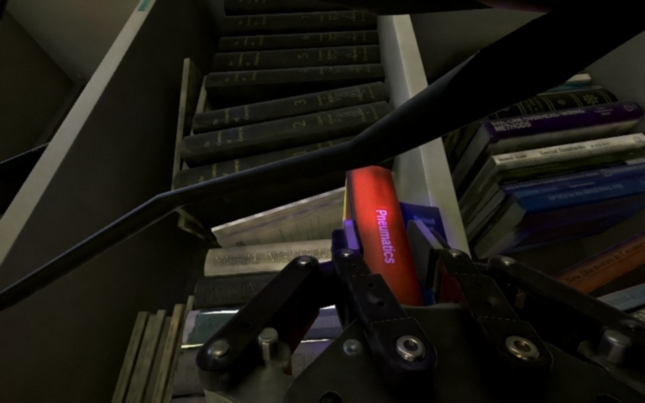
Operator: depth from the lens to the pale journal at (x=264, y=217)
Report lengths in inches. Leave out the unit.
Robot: 13.9
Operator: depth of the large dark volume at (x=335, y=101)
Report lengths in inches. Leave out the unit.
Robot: 15.9
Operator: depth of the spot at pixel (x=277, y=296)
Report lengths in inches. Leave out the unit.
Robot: 3.7
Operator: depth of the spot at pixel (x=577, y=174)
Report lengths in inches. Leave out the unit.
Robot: 16.1
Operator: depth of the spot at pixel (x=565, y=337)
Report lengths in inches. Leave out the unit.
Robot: 3.7
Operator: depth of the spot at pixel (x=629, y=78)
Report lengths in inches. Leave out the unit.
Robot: 17.8
